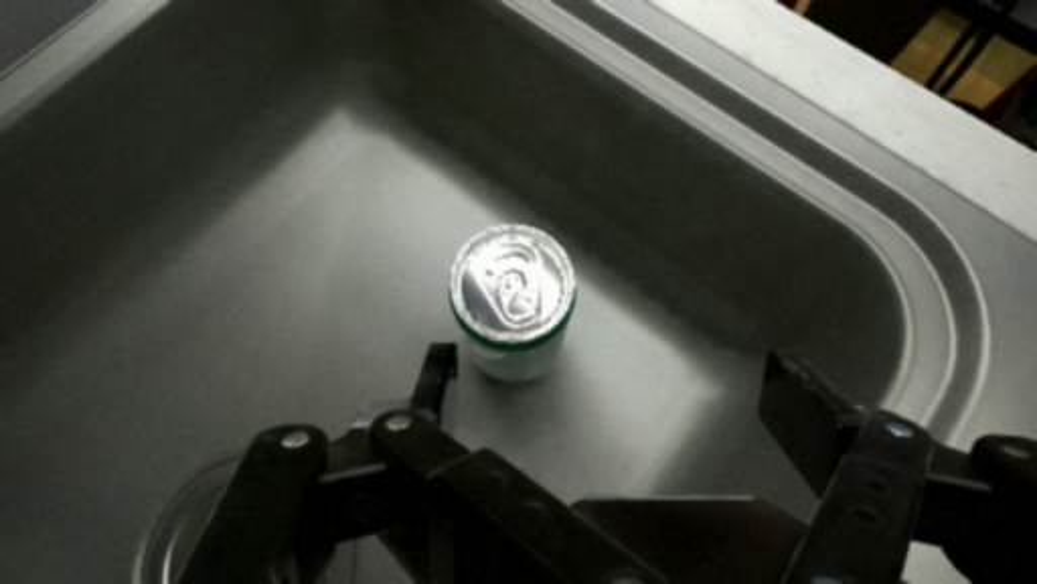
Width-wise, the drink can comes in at 0.053 metres.
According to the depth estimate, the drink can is 0.247 metres from the camera.
